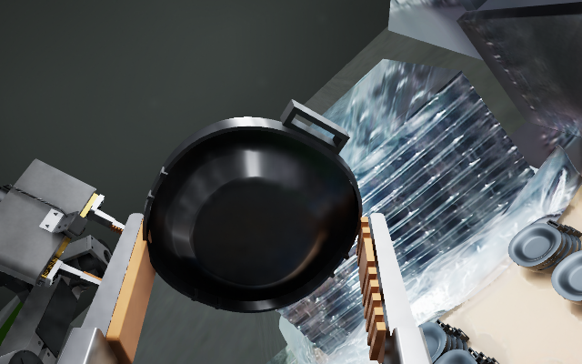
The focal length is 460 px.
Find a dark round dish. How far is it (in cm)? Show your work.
Location: (214, 200)
Endpoints: (147, 245), (357, 182)
Span in pixels = sqrt((357 - 147)**2 + (245 - 182)**2) = 219 px
Actual span ~ 6.4 cm
Depth = focal length * actual span / span in pixels = 460 * 6.4 / 219 = 13.4 cm
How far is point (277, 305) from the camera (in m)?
0.148
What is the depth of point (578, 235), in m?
0.554
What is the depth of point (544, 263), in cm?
53.2
